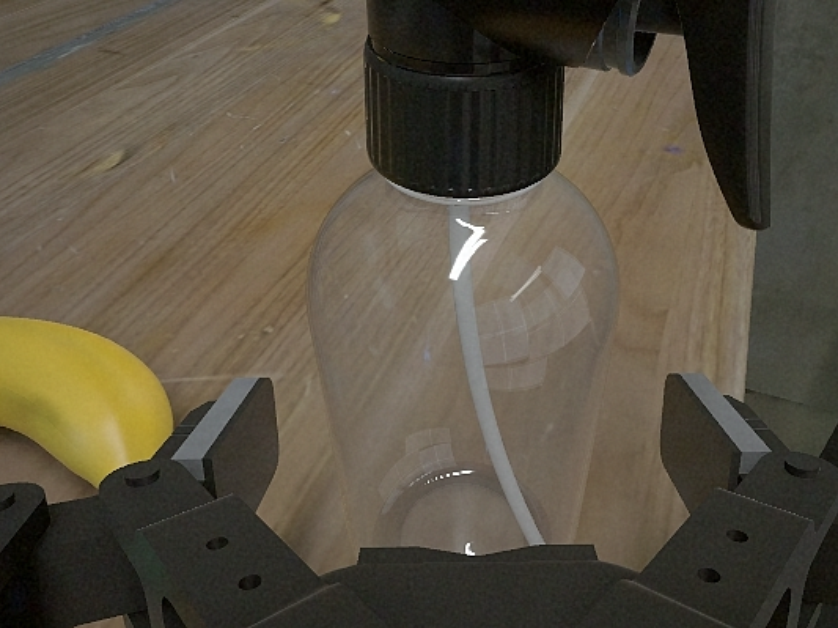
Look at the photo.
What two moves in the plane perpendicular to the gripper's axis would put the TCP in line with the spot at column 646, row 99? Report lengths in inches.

4.6 inches to the right, then 2.5 inches up.

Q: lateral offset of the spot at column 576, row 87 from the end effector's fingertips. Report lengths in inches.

2.9 inches to the right.

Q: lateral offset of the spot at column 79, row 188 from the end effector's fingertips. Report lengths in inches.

7.5 inches to the left.

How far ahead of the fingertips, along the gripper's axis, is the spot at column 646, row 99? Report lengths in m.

About 0.306 meters.

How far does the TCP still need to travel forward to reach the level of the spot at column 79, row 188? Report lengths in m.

About 0.206 meters.

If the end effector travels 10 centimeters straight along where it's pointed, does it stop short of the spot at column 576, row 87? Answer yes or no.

Yes.

